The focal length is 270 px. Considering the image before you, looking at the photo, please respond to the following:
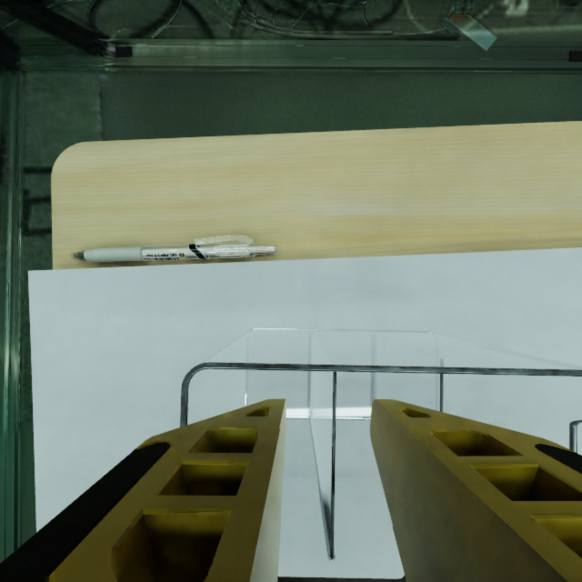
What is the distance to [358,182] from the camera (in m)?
0.200

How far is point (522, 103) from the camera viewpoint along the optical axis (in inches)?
33.07

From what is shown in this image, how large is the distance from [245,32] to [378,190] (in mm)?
1012

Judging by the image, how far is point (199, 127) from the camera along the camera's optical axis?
0.846 m

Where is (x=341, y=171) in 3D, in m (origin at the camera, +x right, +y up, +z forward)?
(0.037, 0.089, 0.200)

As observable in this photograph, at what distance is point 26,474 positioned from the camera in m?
0.818

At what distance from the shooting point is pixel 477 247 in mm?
199

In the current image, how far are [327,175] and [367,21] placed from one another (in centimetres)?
101.6

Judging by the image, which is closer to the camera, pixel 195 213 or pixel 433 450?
pixel 433 450

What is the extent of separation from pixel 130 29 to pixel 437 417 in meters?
1.291

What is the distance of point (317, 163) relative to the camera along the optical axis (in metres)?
0.200

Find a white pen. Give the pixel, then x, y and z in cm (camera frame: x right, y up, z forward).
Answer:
[187,250], at (-7.2, 2.8, 18.8)

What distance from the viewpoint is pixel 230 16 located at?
85.6 cm

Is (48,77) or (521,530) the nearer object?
(521,530)

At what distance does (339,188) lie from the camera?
0.656 feet

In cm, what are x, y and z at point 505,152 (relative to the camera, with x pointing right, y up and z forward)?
(15.9, 10.3, 20.1)

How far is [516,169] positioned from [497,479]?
239 millimetres

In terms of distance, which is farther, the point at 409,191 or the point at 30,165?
the point at 30,165
